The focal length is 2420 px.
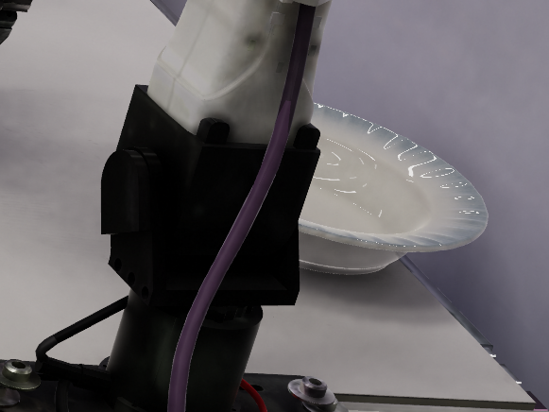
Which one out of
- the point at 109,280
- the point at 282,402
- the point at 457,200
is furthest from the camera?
the point at 457,200

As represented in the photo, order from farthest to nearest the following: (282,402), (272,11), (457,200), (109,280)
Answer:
(457,200) > (109,280) > (282,402) > (272,11)

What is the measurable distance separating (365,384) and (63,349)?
0.548ft

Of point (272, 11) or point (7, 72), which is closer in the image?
point (272, 11)

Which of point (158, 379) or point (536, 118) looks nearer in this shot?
point (158, 379)

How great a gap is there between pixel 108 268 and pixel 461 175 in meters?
0.269

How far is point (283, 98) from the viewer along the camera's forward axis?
1.057 m

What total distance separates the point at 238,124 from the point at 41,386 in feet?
0.518

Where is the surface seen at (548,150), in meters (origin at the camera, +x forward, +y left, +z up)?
(1.430, -0.162, 0.033)

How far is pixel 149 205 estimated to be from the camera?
42.37 inches

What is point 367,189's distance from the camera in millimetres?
1476

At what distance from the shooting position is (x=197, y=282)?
3.592ft

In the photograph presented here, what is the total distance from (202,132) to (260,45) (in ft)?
0.150

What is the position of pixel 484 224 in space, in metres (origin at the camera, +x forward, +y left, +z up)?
(1.403, -0.122, -0.011)

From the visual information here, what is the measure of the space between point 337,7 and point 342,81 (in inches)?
2.11

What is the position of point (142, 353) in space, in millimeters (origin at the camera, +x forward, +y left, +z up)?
(1100, 60, -67)

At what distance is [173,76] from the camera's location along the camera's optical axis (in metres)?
1.079

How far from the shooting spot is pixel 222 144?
3.499 ft

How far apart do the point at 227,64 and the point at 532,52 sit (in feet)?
1.420

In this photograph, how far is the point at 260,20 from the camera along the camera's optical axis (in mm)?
1053

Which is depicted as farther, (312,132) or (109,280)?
(109,280)

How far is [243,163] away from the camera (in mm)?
1077

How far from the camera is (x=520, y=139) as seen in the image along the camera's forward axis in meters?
1.456
